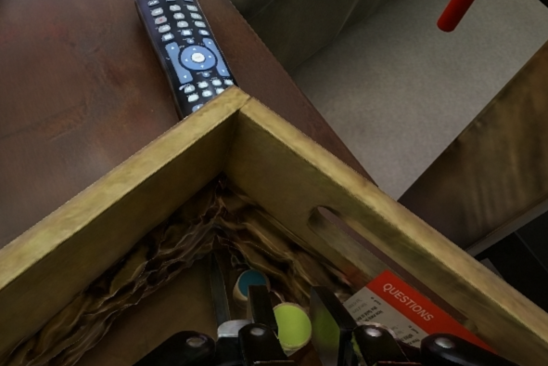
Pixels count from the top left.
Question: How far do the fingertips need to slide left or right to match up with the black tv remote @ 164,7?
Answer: Left by 6.6 cm.

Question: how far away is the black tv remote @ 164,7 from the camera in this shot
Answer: 32.7 cm.

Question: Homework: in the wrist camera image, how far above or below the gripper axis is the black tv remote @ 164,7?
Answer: Up by 15.5 cm.

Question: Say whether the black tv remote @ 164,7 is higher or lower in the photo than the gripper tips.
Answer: Higher.

